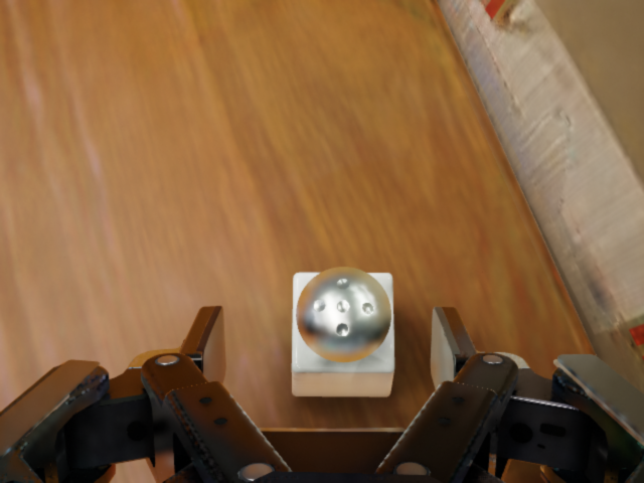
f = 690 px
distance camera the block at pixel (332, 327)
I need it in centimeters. 17.4 cm or so.
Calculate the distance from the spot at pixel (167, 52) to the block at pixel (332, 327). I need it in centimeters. Just about 16.4 cm.
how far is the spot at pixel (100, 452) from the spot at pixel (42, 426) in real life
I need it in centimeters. About 2.4 cm apart.
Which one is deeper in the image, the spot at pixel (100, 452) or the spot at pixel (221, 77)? The spot at pixel (221, 77), it's more distant.
